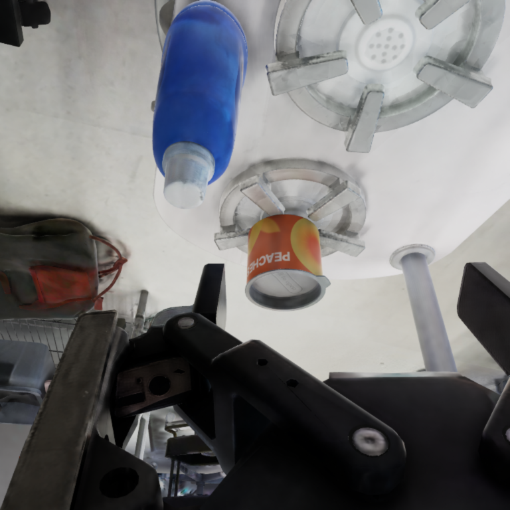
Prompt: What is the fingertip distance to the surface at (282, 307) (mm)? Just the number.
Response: 217

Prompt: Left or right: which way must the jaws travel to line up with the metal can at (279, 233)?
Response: left

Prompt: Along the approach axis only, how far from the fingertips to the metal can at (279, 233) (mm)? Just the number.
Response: 178

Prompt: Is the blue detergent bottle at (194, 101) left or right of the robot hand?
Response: left

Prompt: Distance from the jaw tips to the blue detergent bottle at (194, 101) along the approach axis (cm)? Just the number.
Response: 6.3

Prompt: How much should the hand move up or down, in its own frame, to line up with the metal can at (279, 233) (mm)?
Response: down by 51

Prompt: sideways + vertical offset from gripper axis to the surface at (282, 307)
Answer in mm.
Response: left by 8, then down by 120

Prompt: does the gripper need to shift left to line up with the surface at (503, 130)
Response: No.

